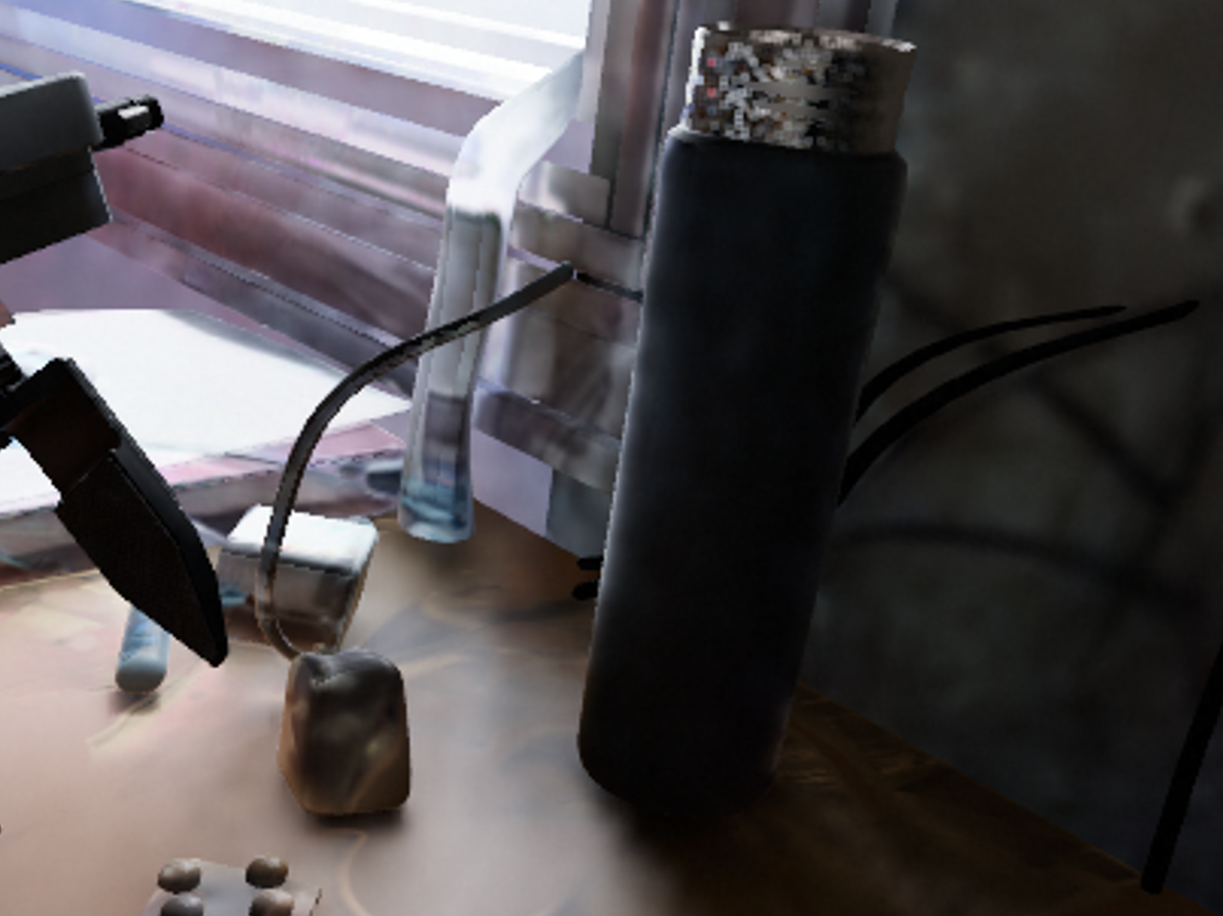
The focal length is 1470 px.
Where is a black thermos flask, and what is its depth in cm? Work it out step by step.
Location: (669, 635)
Edge pixels: (689, 815), (805, 27)
Span in pixels = √((805 − 689)² + (815 − 27)²) = 796 px
True span ≈ 20.6 cm
Distance = focal length × true span / span in pixels = 1470 × 20.6 / 796 = 38.0 cm
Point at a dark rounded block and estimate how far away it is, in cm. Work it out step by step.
Location: (347, 762)
Edge pixels: (336, 655), (347, 812)
Span in pixels = √((347 − 336)² + (812 − 655)²) = 157 px
True span ≈ 4.4 cm
Distance = focal length × true span / span in pixels = 1470 × 4.4 / 157 = 41.2 cm
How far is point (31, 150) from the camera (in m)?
0.250
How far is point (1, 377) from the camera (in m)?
0.300
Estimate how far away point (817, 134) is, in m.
0.341
